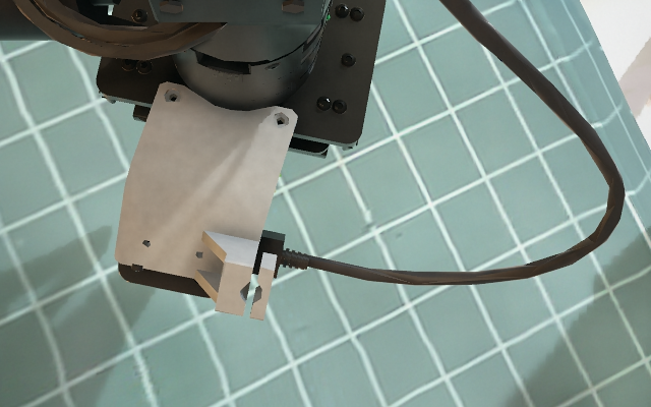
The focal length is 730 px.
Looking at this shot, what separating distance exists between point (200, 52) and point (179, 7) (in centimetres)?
9.7

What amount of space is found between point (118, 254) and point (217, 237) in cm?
3.9

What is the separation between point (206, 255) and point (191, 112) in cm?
5.3

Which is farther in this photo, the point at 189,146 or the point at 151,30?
the point at 189,146

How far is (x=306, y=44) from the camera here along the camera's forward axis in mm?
234

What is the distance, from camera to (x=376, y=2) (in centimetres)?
28.6

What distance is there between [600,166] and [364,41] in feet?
0.351

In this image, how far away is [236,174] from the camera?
26.3 centimetres

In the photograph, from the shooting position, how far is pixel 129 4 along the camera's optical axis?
0.908 feet

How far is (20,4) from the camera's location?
0.160m

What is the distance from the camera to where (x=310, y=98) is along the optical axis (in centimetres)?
27.9

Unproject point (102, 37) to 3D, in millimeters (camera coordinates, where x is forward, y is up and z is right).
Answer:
(157, 36, -48)

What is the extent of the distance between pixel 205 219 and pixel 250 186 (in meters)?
0.021

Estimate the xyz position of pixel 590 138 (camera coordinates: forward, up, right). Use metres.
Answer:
(0.210, 0.019, 0.077)

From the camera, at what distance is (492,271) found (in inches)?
10.88

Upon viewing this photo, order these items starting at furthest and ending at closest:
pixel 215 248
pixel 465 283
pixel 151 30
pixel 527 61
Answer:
pixel 465 283 → pixel 215 248 → pixel 527 61 → pixel 151 30

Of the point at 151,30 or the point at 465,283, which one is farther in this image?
the point at 465,283

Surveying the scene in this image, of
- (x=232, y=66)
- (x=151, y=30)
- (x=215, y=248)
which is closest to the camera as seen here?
(x=151, y=30)

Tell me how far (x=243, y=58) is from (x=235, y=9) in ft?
0.273

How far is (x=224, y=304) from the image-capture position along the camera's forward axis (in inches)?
9.88

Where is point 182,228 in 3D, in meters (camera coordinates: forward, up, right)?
(0.268, -0.009, -0.053)

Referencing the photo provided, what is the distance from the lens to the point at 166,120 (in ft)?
0.864

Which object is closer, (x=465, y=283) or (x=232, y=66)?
(x=232, y=66)
